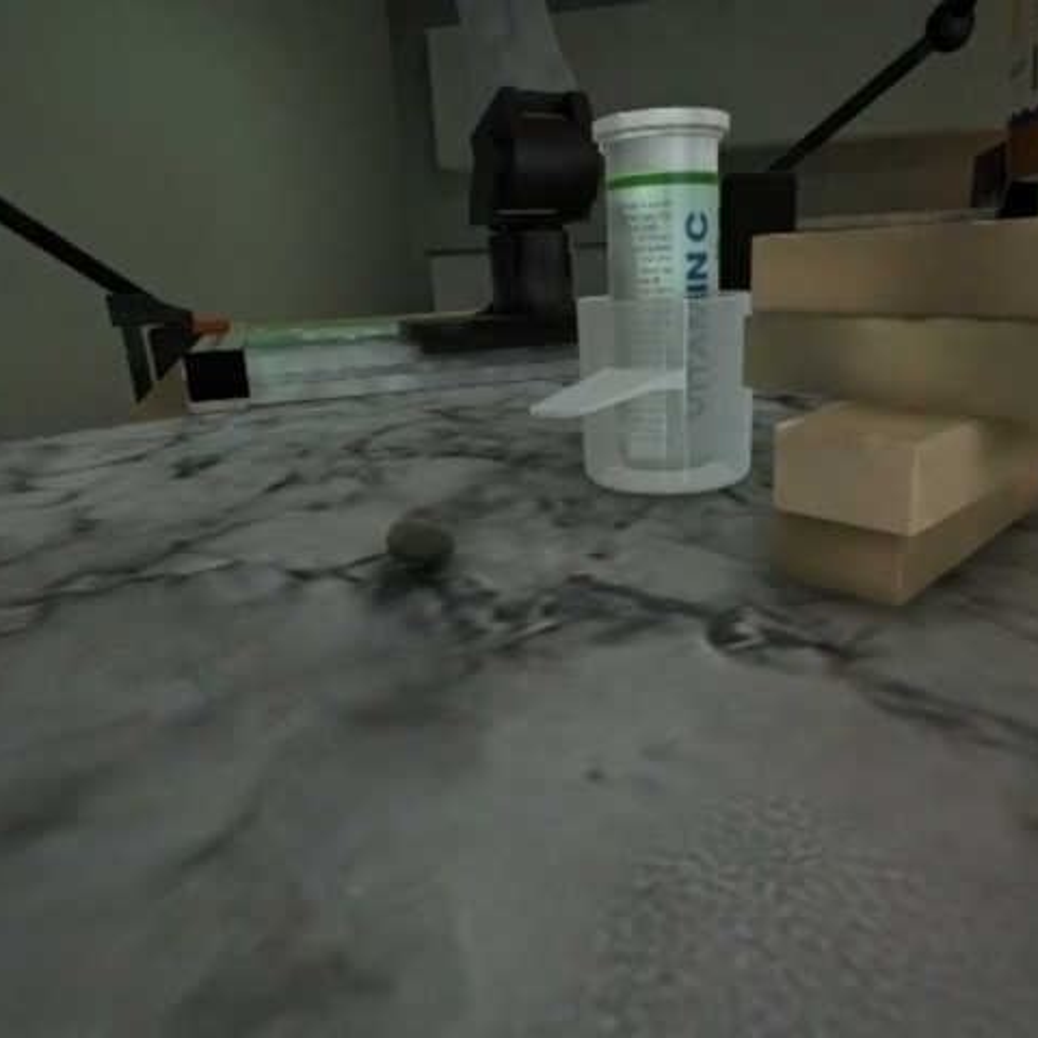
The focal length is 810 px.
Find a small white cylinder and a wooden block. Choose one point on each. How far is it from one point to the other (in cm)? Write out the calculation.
Small white cylinder: at (660, 217), depth ≈ 19.5 cm
Wooden block: at (982, 267), depth ≈ 12.8 cm
Offset in the image plane ≈ 5.5 cm
Depth offset = 19.5 − 12.8 = 6.7 cm
Distance = √(offset in the image plane² + depth offset²) = √(5.5² + 6.7²) = 8.7 cm
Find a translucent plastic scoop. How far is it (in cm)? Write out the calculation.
Pixel: (654, 403)
Opposite edges: (641, 301), (641, 492)
Size in the image = 492 − 301 = 191 px
Physical size ≈ 4.6 cm
Distance from the camera = focal length × physical size ÷ size in the image = 810 × 4.6 ÷ 191 = 19.5 cm
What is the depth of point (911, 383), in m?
0.140
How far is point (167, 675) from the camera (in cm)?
12.5
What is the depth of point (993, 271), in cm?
12.7
